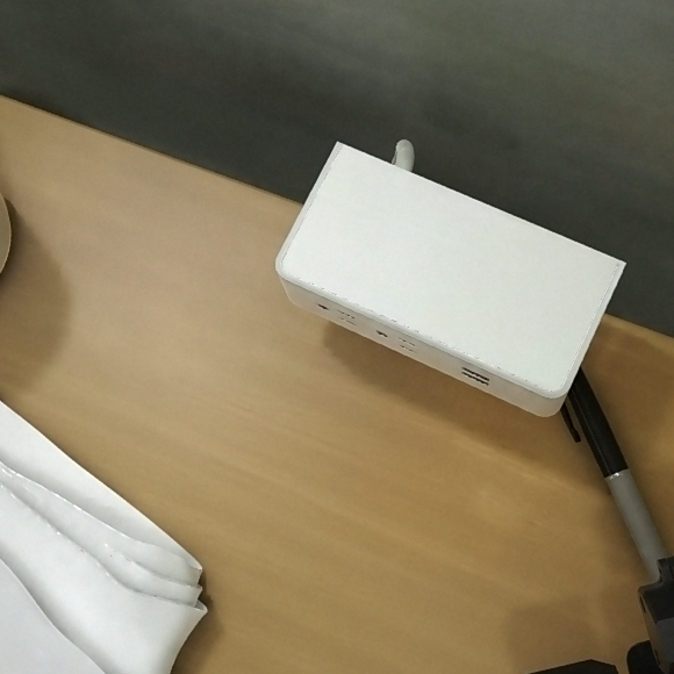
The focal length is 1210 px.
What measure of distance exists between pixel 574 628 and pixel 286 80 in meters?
0.361

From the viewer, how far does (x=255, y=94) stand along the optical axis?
2.508 feet

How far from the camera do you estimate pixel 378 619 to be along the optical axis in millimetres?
572

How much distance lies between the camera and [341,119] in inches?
29.34

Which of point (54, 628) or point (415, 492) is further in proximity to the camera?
point (415, 492)

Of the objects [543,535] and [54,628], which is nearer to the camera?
[54,628]

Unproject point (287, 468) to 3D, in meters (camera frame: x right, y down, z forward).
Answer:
(-0.024, 0.065, 0.594)

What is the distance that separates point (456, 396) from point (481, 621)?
0.107 m

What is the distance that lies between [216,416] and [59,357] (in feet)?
0.291

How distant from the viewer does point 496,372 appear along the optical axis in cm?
51.5

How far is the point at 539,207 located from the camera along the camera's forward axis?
745mm

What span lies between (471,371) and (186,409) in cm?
15.5

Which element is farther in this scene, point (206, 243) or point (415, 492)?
point (206, 243)

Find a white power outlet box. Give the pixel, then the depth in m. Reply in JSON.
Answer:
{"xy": [466, 303], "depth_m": 0.524}

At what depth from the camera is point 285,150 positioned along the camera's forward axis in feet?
2.716

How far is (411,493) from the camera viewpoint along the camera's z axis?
58.6 cm

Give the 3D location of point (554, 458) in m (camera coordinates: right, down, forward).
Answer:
(0.105, 0.058, 0.584)

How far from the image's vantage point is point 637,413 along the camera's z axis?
587 mm
